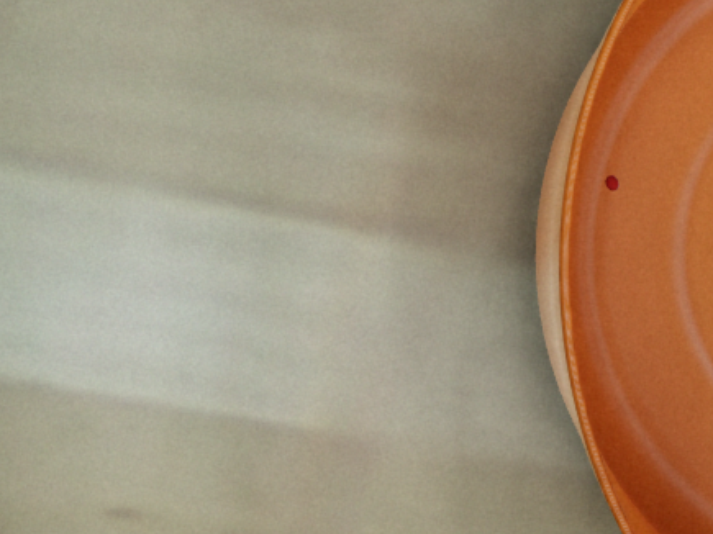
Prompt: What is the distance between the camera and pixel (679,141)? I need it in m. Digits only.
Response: 0.208

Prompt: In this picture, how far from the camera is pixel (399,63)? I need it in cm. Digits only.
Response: 20.4

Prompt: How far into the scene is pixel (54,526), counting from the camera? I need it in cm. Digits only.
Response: 19.9

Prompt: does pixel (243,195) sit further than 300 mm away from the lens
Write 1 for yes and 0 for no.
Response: 0

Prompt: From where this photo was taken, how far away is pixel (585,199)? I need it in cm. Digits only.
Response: 20.6

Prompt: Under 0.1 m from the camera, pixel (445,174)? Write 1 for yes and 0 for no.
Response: 0

